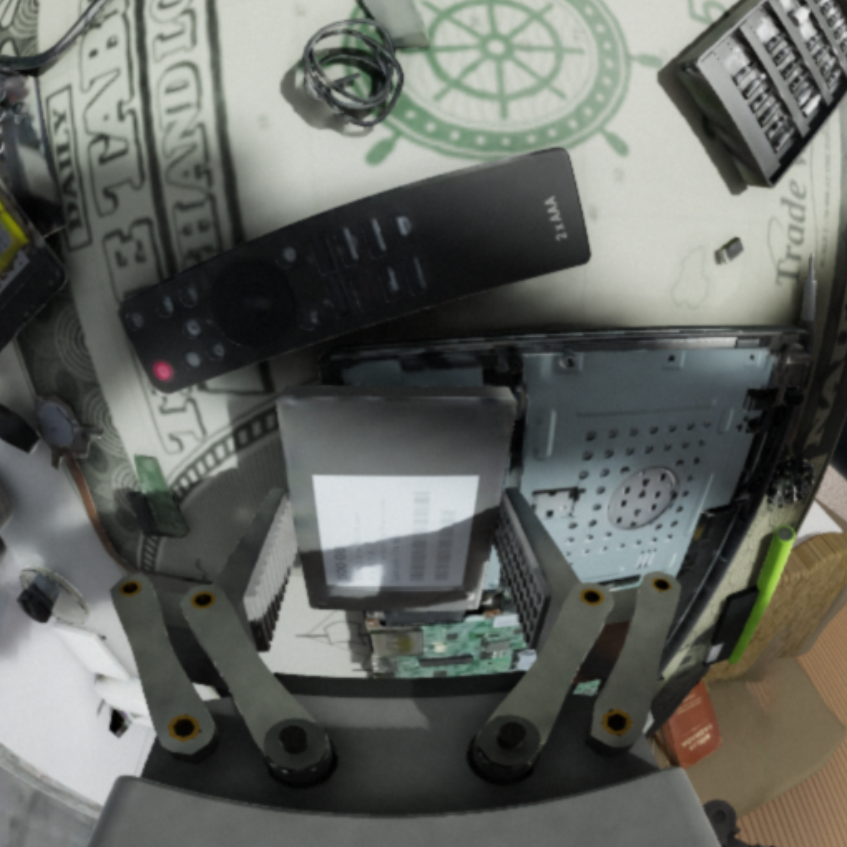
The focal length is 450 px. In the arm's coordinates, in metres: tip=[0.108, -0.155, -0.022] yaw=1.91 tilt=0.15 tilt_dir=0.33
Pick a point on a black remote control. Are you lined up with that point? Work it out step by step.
Black remote control: pixel (499, 205)
Spot straight below the gripper: (394, 467)
Offset right in the image ≈ 0.033 m
Offset up in the image ≈ 0.104 m
Image right, in the arm's axes = (cos(yaw), sin(yaw)) = (cos(1.91), sin(1.91)) = (-0.333, 0.943)
Image up, in the arm's axes = (-sin(yaw), cos(yaw)) = (-0.943, -0.333)
Move = offset right · image right + offset up · image up = 0.033 · (-0.333, 0.943) + 0.104 · (-0.943, -0.333) = (-0.109, -0.004) m
Goal = tip + move = (0.108, -0.155) + (-0.109, -0.004) = (-0.001, -0.159) m
Length of the move = √((-0.109)² + (-0.004)²) = 0.109 m
Lined up (within 0.02 m)? 0.109 ≥ 0.02, so no
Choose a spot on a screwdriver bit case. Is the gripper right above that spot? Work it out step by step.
Screwdriver bit case: pixel (738, 57)
Spot straight below the gripper: (394, 467)
Offset right in the image ≈ 0.142 m
Offset up in the image ≈ 0.186 m
Image right, in the arm's axes = (cos(yaw), sin(yaw)) = (cos(1.91), sin(1.91)) = (-0.333, 0.943)
Image up, in the arm's axes = (-sin(yaw), cos(yaw)) = (-0.943, -0.333)
Move = offset right · image right + offset up · image up = 0.142 · (-0.333, 0.943) + 0.186 · (-0.943, -0.333) = (-0.223, 0.072) m
Goal = tip + move = (0.108, -0.155) + (-0.223, 0.072) = (-0.115, -0.083) m
Length of the move = √((-0.223)² + 0.072²) = 0.234 m
Lined up (within 0.02 m)? 0.234 ≥ 0.02, so no
